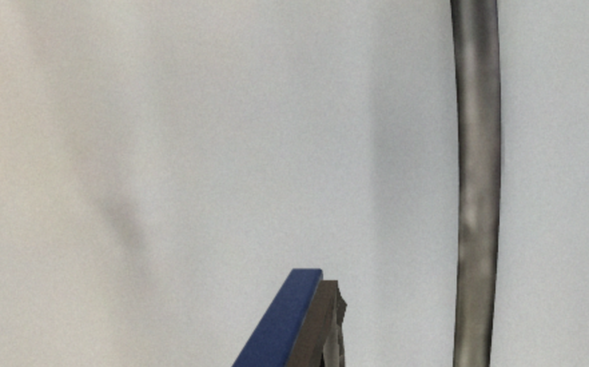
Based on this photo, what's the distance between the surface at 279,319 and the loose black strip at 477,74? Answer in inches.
Roughly 2.1 inches
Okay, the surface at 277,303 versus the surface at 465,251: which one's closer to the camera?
The surface at 277,303
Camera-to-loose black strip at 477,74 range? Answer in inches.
Roughly 4.0 inches
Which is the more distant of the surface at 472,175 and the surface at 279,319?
The surface at 472,175
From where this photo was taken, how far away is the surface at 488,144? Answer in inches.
Roughly 4.1 inches
